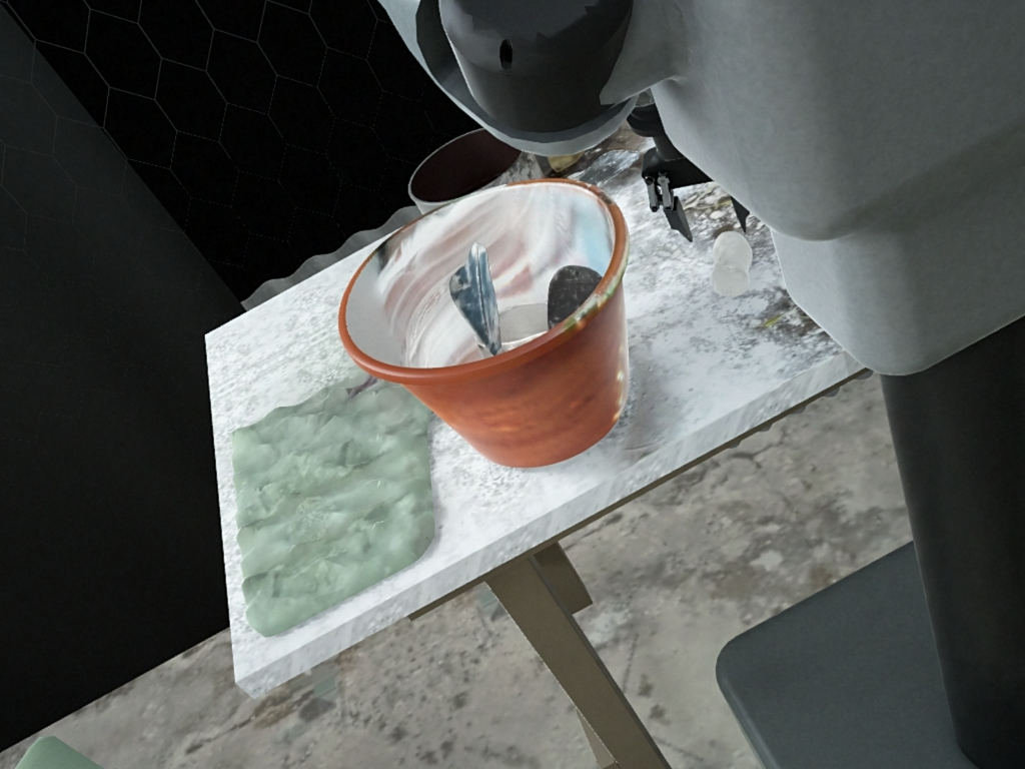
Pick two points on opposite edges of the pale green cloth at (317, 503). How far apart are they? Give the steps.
Actual size ≈ 22.2 cm
Opposite edges: (236, 537), (429, 458)
Size in pixels = √((429 - 236)² + (537 - 458)²) = 209 px
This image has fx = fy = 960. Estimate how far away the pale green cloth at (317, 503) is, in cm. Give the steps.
Depth = focal length · actual size / size in pixels = 960 · 22.2 / 209 = 102.0 cm
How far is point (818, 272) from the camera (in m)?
0.643
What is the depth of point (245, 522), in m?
1.031
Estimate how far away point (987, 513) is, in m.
0.794
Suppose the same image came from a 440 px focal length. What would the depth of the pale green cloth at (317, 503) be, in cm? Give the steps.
Depth = focal length · actual size / size in pixels = 440 · 22.2 / 209 = 46.7 cm
